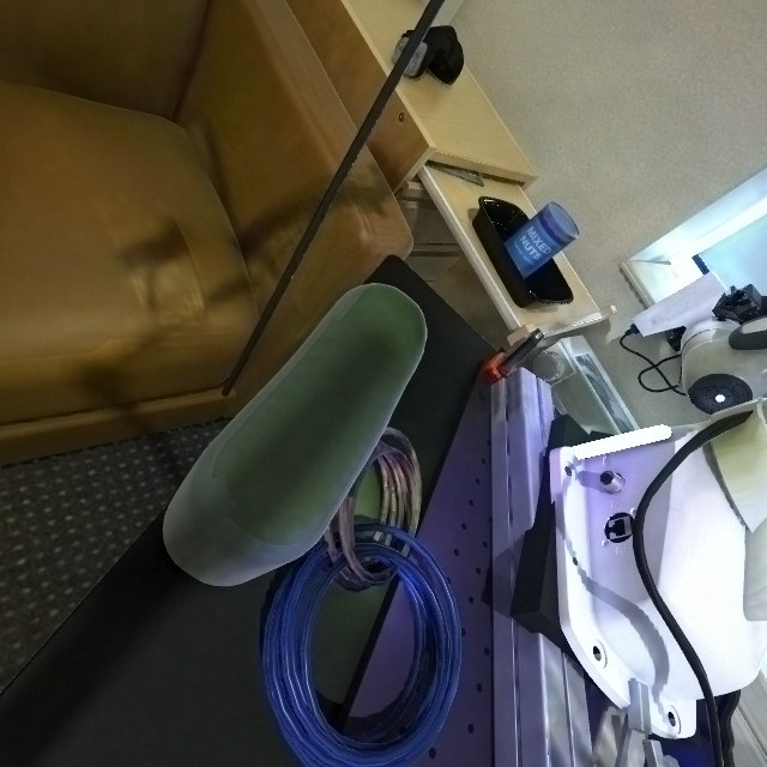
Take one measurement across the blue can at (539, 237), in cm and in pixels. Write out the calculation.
Real size ≈ 7.0 cm
Edges: (527, 221), (554, 256)
Apparent size = sqrt((554 - 527)^2 + (256 - 221)^2) = 44 px
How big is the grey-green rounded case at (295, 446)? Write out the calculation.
Real size ≈ 18.4 cm
Edges: (200, 581), (404, 294)
Apparent size = sqrt((404 - 200)^2 + (581 - 294)^2) = 352 px
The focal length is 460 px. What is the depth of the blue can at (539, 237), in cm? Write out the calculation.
Depth = focal length * real size / apparent size = 460 * 7.0 / 44 = 73.2 cm
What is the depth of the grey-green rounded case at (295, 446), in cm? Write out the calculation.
Depth = focal length * real size / apparent size = 460 * 18.4 / 352 = 24.0 cm
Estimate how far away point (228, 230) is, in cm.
80.0
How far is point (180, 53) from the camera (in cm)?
79.8
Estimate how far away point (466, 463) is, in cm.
43.0
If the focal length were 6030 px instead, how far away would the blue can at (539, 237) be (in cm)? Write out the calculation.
Depth = focal length * real size / apparent size = 6030 * 7.0 / 44 = 959.3 cm
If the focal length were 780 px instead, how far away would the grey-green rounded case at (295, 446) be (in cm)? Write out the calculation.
Depth = focal length * real size / apparent size = 780 * 18.4 / 352 = 40.8 cm
